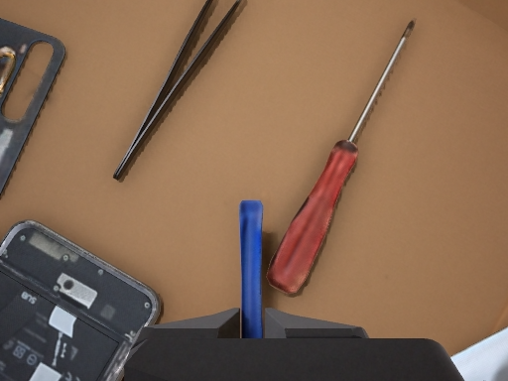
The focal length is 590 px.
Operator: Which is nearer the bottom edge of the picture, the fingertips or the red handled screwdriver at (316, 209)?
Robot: The fingertips are nearer the bottom of the picture than the red handled screwdriver at (316, 209).
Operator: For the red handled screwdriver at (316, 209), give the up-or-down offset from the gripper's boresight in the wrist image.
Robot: Approximately 2.9 centimetres up.
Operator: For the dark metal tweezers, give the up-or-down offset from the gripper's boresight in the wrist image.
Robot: Approximately 4.9 centimetres up.
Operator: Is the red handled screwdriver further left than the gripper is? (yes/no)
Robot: No.
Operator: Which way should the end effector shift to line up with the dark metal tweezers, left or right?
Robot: Going by the photo, left.
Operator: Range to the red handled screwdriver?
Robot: Maybe 25.3 centimetres.
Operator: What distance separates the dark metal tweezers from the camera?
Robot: 26.3 centimetres.
